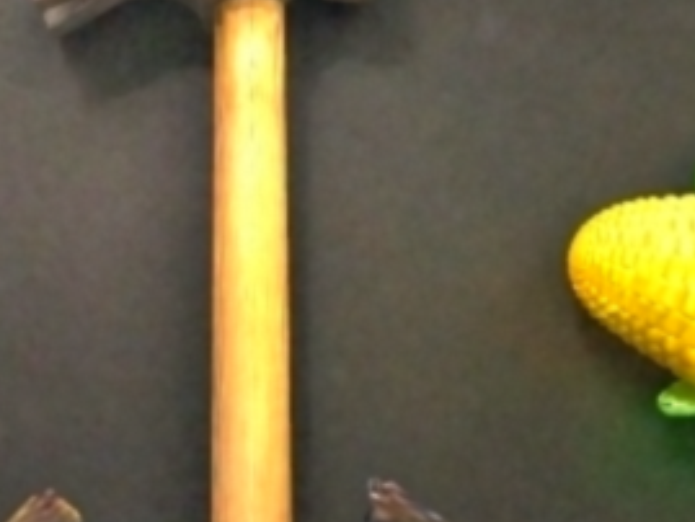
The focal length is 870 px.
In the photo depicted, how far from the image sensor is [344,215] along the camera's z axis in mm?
187

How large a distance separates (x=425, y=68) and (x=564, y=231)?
4.6cm

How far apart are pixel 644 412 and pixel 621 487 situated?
1.6 centimetres

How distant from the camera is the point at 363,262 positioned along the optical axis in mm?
185

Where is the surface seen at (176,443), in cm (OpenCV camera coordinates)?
(-3.4, 3.6, 17.4)

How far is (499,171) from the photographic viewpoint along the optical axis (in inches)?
7.59

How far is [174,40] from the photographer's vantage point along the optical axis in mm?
189

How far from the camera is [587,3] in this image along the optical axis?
0.203 meters

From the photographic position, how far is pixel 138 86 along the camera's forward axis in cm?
18.6

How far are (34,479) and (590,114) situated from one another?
140 mm

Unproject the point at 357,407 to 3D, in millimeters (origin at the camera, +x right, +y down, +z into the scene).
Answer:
(1, 29, 180)

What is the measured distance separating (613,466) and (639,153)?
6.6 cm

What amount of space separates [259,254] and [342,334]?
29 millimetres

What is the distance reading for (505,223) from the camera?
19.1 centimetres

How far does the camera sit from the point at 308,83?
191 mm

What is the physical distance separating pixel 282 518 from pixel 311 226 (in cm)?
5.9

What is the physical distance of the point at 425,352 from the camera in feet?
0.603

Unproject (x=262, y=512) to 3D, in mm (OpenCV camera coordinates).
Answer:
(-16, 45, 158)
